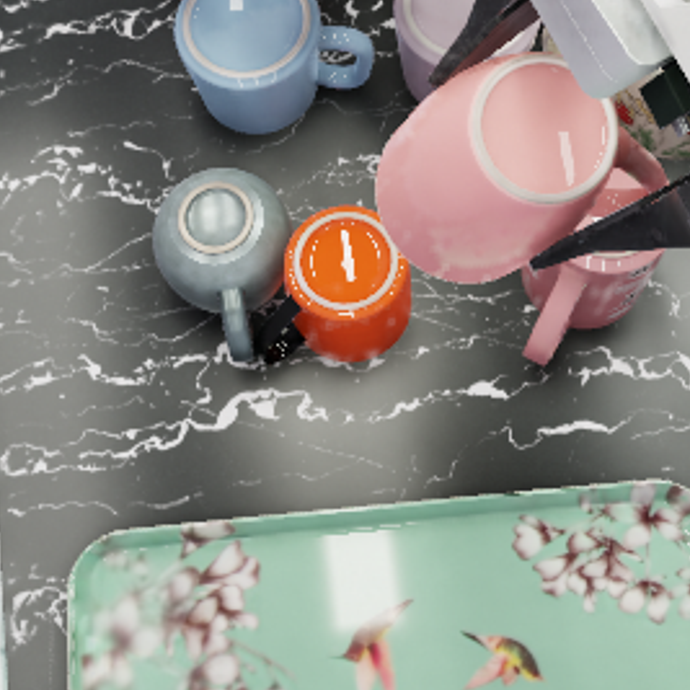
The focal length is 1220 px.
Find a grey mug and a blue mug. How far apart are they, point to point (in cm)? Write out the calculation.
Grey mug: pixel (236, 213), depth ≈ 82.1 cm
Blue mug: pixel (239, 60), depth ≈ 85.5 cm
Difference in the image plane ≈ 11.1 cm
Depth difference = 85.5 - 82.1 = 3.4 cm
Straight-line distance = √(difference in the image plane² + depth difference²) = √(11.1² + 3.4²) = 11.6 cm
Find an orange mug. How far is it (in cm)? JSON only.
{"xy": [370, 288], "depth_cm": 80.1}
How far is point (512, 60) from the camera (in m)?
0.44
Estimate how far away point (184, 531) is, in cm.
83.3
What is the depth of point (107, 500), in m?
0.86
